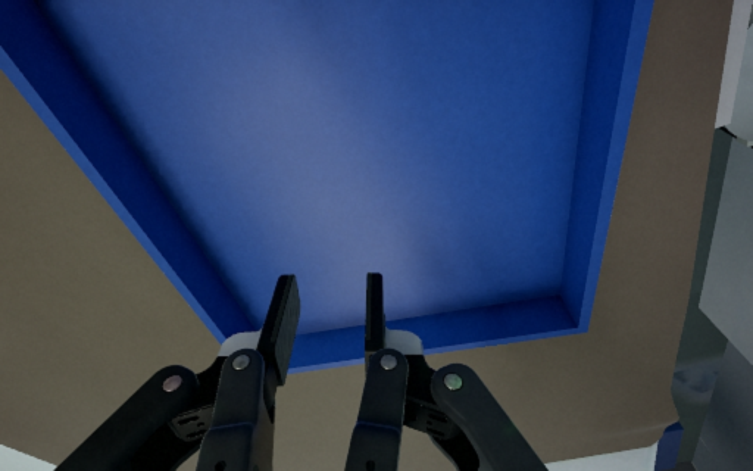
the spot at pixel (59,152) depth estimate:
23.3 cm.
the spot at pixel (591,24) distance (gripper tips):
18.7 cm.
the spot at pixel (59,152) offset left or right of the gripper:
18.5 cm left.
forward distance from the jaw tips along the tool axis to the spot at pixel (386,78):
10.6 cm.
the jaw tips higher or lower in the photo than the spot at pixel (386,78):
Lower.
